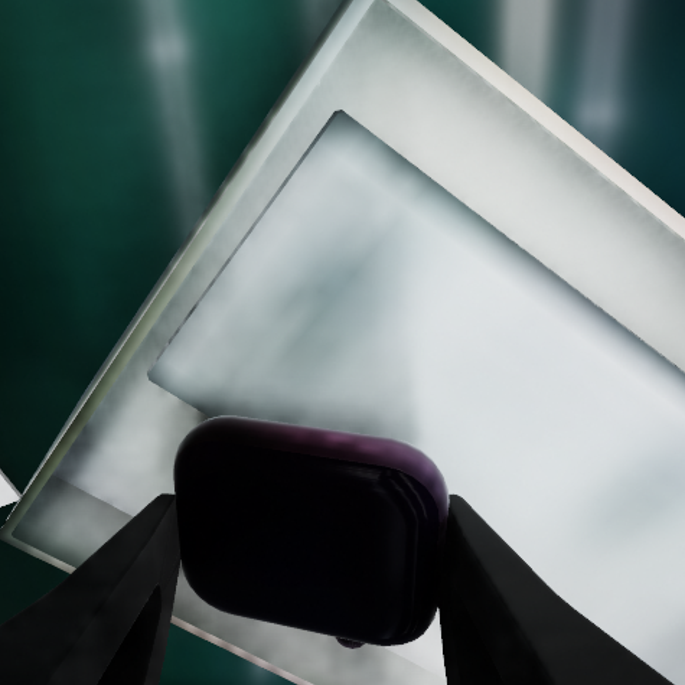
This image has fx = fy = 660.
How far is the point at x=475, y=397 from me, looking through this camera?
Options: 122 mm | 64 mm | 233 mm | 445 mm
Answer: 122 mm
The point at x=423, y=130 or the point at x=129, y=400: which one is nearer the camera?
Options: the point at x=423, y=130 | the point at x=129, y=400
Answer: the point at x=423, y=130
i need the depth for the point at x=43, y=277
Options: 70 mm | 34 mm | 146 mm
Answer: 146 mm
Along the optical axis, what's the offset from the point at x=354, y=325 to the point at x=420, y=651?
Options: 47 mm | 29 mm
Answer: 47 mm
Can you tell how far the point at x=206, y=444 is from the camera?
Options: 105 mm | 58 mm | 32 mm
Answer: 105 mm
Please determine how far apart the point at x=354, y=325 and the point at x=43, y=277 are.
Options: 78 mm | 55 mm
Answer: 78 mm
